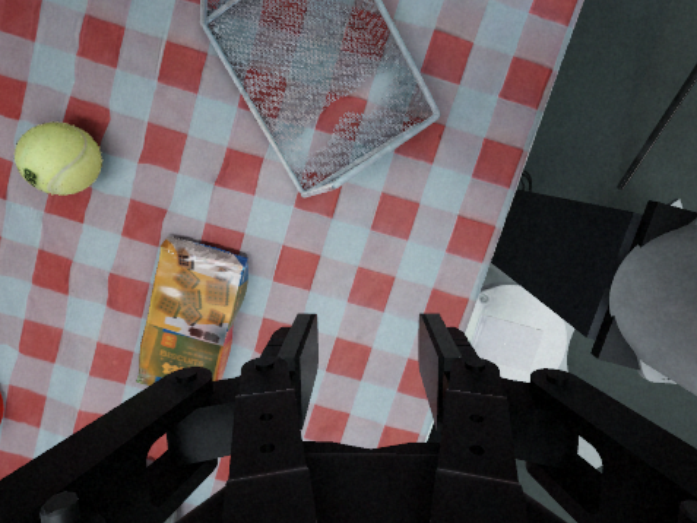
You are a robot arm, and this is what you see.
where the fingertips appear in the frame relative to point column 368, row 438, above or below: above
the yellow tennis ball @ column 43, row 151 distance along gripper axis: 22.1 centimetres
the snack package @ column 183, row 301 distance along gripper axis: 26.3 centimetres
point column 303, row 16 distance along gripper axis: 29.1 centimetres
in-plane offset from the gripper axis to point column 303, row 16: 6.1 centimetres to the left and 19.7 centimetres up
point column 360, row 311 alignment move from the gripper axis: 0.6 centimetres to the left and 9.7 centimetres down
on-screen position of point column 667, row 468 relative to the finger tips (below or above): below
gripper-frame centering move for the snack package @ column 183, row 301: 18.2 centimetres to the left and 7.8 centimetres down
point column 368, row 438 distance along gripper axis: 29.0 centimetres
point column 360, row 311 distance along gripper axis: 29.0 centimetres
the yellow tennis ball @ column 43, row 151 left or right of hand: left
